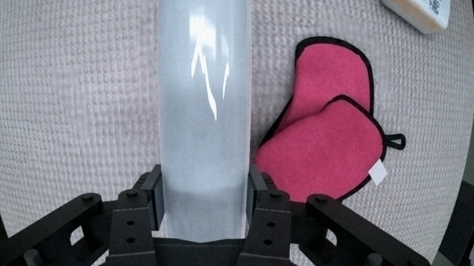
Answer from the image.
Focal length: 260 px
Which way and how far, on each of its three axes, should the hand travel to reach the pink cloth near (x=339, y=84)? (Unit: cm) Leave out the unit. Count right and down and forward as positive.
[12.6, -5.6, 9.6]

